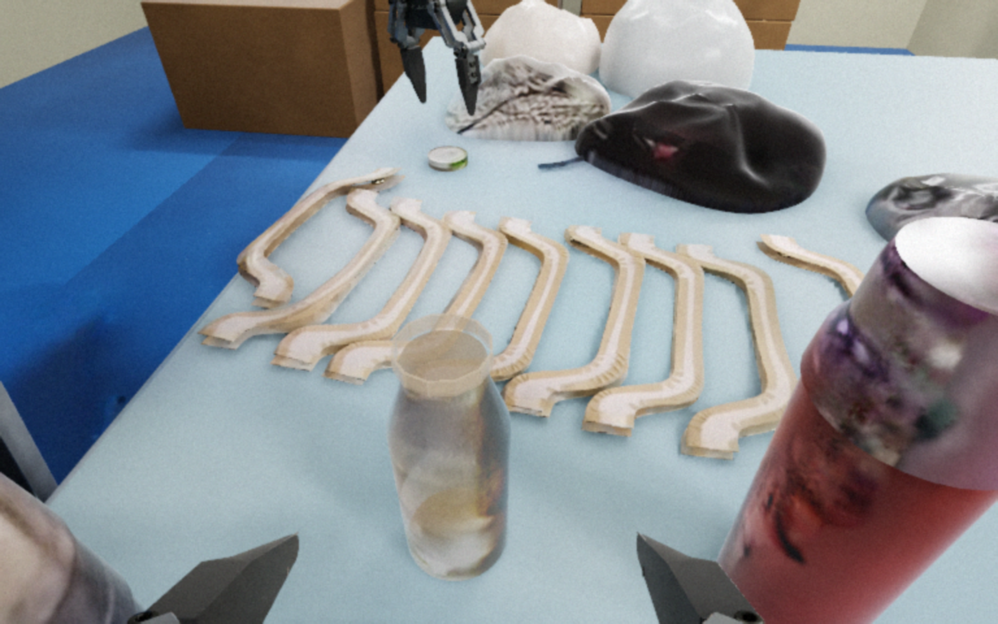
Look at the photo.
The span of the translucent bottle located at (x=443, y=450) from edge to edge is 61 mm.
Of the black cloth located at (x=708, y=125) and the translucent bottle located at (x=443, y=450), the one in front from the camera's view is the translucent bottle.
